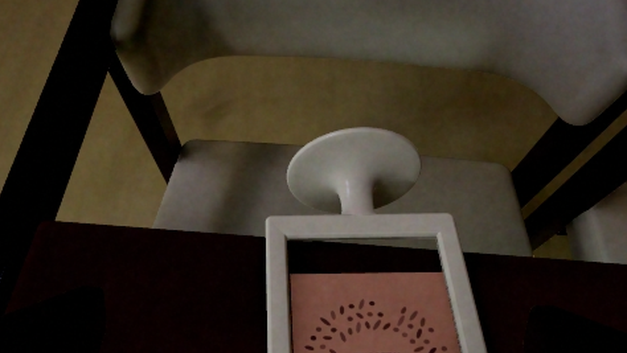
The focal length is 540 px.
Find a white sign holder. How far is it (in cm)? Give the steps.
Pixel: (359, 315)
Edge pixels: (267, 298), (473, 294)
Apparent size = sqrt((473 - 267)**2 + (298 - 294)**2) = 206 px
Physical size ~ 11.7 cm
Depth = focal length * physical size / apparent size = 540 * 11.7 / 206 = 30.7 cm
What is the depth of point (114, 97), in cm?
149.5
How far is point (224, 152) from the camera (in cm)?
86.7
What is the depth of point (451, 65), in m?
0.712
